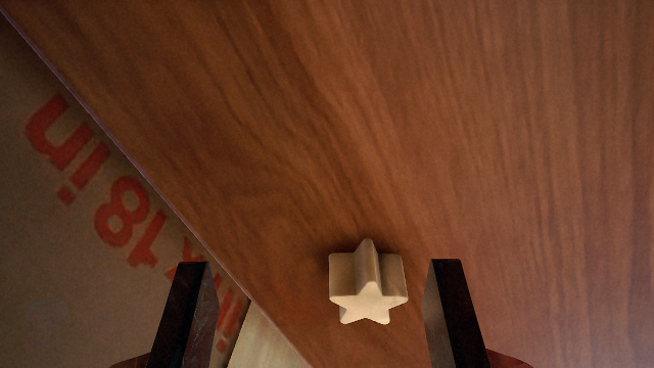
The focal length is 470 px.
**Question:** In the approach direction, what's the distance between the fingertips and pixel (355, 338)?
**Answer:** Close to 0.069 m.

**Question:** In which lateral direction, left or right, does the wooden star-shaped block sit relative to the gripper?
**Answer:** Easy: right.

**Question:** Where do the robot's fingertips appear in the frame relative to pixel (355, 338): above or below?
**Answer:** In the frame, the robot's fingertips are above pixel (355, 338).

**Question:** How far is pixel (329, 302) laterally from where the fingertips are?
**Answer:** It's 0.003 m right.

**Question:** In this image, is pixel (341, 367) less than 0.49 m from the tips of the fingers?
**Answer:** yes

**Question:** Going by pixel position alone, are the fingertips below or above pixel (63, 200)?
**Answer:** In the image, the fingertips are below pixel (63, 200).

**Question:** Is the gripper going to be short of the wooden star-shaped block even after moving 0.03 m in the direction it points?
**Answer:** yes

